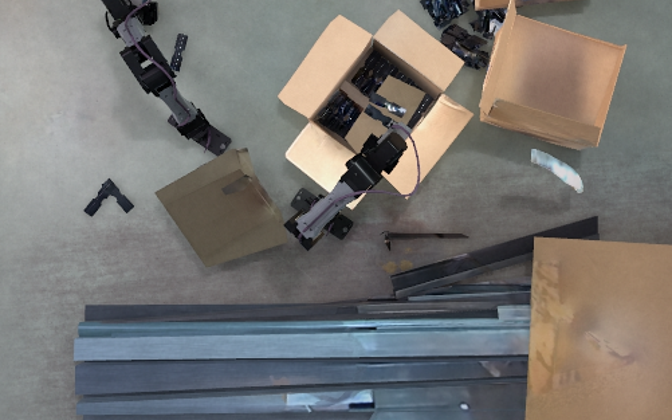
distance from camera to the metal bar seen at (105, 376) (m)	2.15
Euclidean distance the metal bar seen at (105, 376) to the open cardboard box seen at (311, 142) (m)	0.92
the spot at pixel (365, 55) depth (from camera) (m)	2.28
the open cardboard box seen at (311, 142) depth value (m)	2.14
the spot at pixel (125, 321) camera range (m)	2.18
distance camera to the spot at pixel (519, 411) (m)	2.20
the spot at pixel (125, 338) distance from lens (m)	2.14
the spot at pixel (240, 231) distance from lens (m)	2.14
